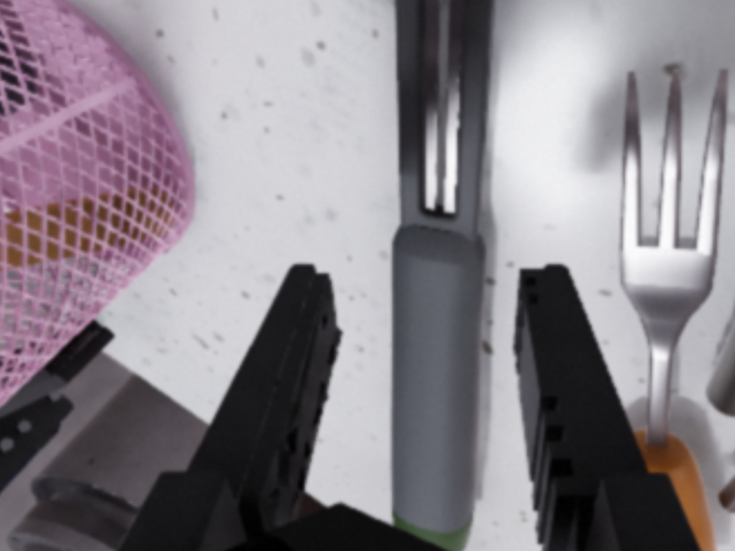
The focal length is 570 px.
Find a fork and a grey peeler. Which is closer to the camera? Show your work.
Fork: at (650, 276), depth ≈ 11.2 cm
Grey peeler: at (429, 404), depth ≈ 13.6 cm
Compare the depths: 11.2 < 13.6
Answer: fork
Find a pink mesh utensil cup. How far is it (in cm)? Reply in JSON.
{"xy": [86, 101], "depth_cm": 11.0}
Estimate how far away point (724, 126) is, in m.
0.093
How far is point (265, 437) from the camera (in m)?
0.061
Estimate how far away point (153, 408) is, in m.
0.443
